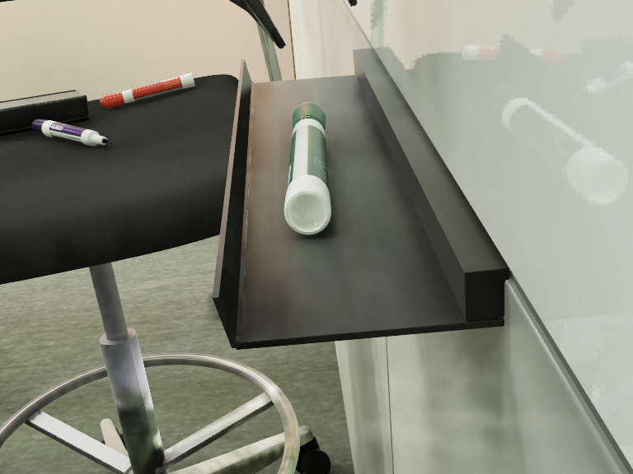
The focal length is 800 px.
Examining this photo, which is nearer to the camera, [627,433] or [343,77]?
[627,433]

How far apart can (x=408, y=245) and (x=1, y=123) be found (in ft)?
2.50

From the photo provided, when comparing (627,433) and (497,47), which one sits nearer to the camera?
(627,433)

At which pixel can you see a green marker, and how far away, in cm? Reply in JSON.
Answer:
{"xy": [311, 164], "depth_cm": 30.7}

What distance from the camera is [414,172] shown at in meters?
0.30

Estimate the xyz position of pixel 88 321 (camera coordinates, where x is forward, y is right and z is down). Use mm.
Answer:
(2041, -584, 216)

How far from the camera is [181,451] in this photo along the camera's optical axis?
46.86 inches

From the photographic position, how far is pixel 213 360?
1332 mm

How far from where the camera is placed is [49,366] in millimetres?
1864

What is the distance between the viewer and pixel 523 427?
22.1 cm

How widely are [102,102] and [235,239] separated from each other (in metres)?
0.79

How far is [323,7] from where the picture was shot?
973mm

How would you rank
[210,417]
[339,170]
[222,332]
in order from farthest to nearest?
[222,332] → [210,417] → [339,170]

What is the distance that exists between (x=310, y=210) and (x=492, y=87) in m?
0.09

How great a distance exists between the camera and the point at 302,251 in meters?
0.28

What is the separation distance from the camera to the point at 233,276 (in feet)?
0.83

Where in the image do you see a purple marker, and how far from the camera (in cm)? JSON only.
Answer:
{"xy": [82, 136], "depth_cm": 85.0}

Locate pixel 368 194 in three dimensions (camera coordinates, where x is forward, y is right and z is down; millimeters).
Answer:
(323, 21, -17)

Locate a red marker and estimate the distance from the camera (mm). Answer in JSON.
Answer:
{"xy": [156, 90], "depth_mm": 1016}

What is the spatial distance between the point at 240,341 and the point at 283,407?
3.270 feet
